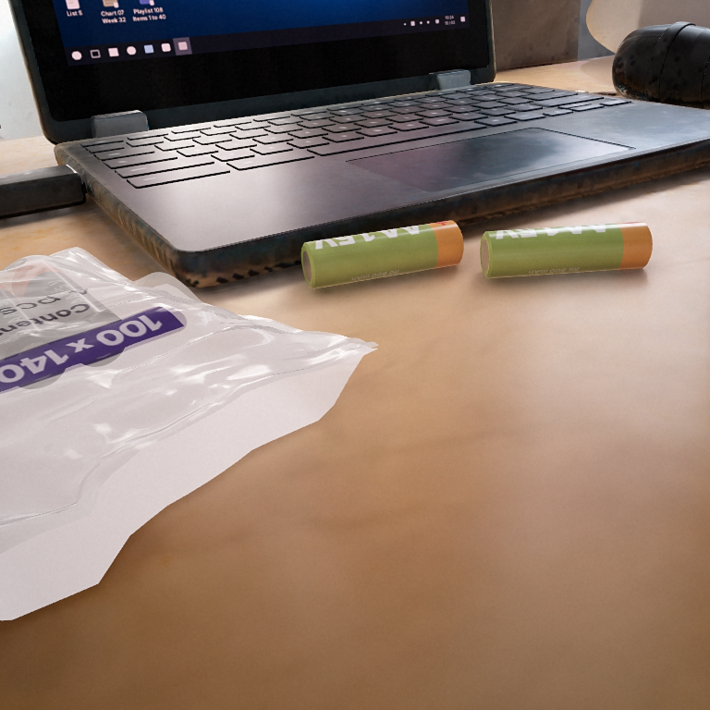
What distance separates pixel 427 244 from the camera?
0.734ft

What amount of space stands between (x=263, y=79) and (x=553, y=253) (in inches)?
10.66

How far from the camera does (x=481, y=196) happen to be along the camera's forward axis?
0.260 meters

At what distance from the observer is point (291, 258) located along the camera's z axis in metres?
0.231

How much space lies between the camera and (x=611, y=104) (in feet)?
1.295

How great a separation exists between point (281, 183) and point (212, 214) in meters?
0.043

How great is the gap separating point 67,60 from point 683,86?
0.338 meters

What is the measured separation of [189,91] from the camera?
0.406m

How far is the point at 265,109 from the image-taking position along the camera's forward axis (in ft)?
1.405

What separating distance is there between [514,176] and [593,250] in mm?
69

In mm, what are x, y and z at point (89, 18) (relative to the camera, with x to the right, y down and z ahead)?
(-138, -175, 374)

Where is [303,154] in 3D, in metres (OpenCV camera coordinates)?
(-0.023, -0.088, 0.318)

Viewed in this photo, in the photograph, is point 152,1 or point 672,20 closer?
point 152,1

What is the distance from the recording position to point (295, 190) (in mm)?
270

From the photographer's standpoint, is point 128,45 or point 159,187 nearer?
point 159,187

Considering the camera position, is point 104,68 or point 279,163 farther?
point 104,68

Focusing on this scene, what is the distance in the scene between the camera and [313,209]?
24.8 centimetres

